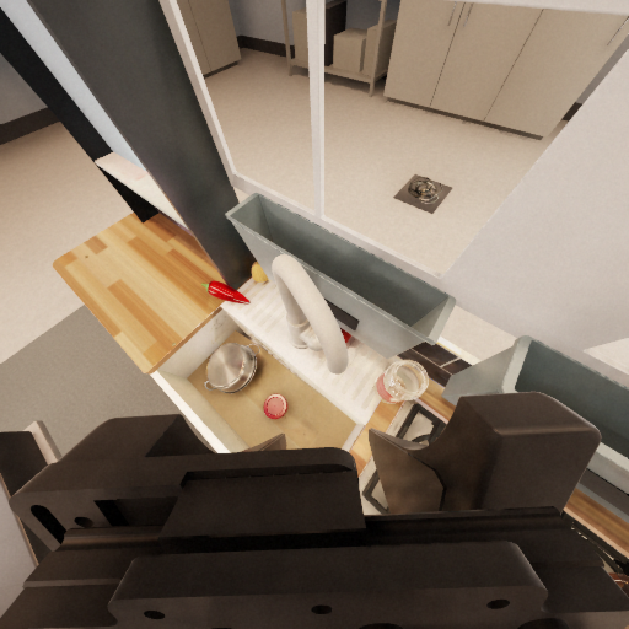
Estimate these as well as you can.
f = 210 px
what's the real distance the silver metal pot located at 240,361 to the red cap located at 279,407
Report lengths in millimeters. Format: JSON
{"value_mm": 112}

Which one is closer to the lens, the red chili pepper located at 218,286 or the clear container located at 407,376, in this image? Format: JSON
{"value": "clear container"}

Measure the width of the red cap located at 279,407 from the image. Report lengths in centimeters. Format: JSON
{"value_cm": 4.6}

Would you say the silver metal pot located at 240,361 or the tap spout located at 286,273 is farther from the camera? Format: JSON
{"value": "silver metal pot"}

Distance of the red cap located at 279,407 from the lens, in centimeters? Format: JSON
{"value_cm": 39.1}

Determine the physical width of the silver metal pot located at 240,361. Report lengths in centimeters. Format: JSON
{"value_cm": 9.7}

